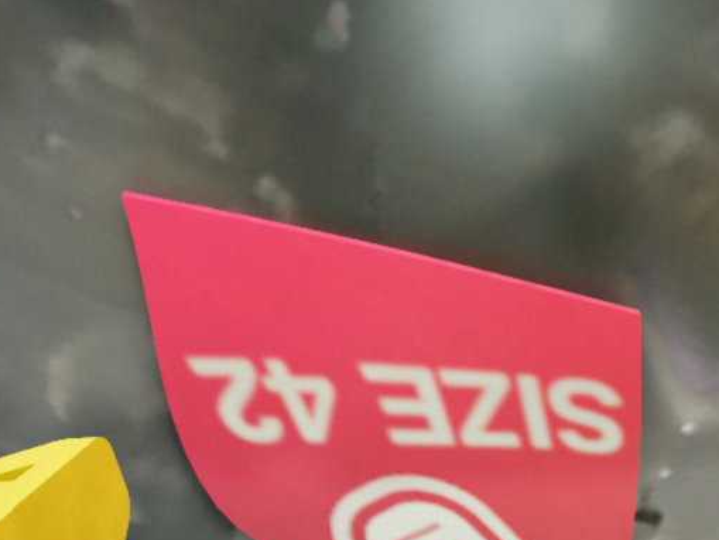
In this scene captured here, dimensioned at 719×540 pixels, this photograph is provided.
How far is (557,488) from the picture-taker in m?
0.119

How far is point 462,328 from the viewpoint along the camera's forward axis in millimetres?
105

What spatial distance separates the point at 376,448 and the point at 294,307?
0.028m

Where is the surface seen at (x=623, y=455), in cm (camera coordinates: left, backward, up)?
(-4.2, -11.5, -3.0)

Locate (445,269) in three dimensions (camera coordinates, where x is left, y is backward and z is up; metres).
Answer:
(-0.012, -0.100, 0.000)

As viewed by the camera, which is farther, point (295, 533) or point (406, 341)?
point (295, 533)

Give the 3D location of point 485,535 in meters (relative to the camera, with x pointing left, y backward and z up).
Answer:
(-0.022, -0.126, -0.046)

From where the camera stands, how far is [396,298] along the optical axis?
4.06 inches

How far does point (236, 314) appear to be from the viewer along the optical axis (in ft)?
0.347

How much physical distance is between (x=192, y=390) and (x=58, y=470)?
29 millimetres

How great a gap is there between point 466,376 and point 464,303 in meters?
0.013

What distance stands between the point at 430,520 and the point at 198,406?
4.4 centimetres

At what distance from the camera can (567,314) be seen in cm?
10.1

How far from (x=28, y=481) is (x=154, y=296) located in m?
0.030

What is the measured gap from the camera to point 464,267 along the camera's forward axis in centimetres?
10.0

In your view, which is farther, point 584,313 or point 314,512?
point 314,512

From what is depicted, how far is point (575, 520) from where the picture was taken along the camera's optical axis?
123mm

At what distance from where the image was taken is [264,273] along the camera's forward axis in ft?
0.336

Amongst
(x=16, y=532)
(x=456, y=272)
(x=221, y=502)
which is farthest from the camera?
(x=221, y=502)

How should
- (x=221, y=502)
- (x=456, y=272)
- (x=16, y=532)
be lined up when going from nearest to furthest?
1. (x=16, y=532)
2. (x=456, y=272)
3. (x=221, y=502)

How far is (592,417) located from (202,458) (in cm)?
6.1

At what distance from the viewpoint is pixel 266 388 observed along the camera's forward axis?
0.367ft
